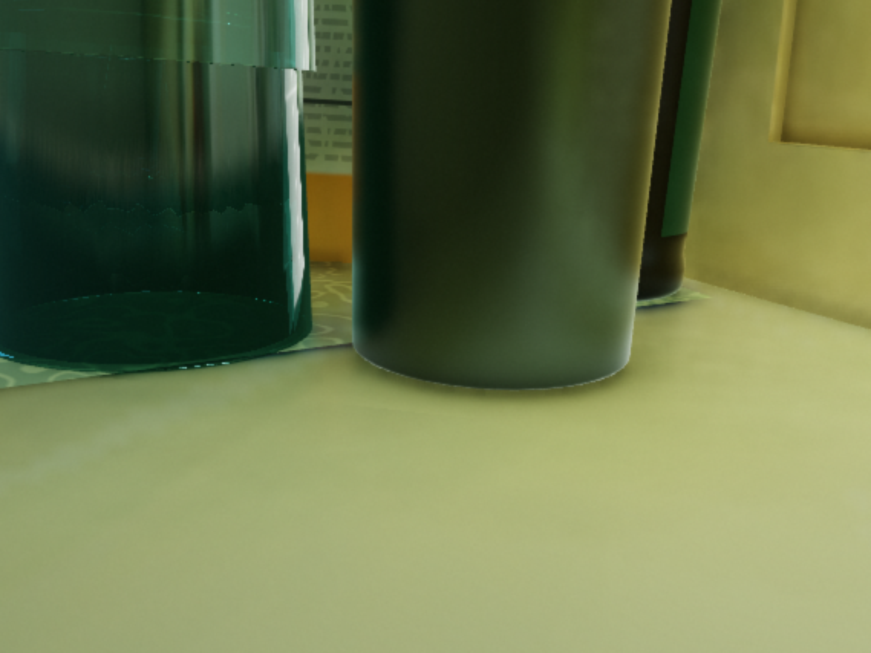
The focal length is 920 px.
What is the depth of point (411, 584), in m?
0.12
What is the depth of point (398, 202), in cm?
20.0
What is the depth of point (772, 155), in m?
0.32
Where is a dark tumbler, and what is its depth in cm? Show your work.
Pixel: (550, 181)
Edge pixels: (352, 46), (665, 46)
Apparent span = 665 − 352 = 313 px
Physical span ≈ 7.0 cm
Distance = focal length × physical span ÷ apparent span = 920 × 7.0 ÷ 313 = 20.6 cm
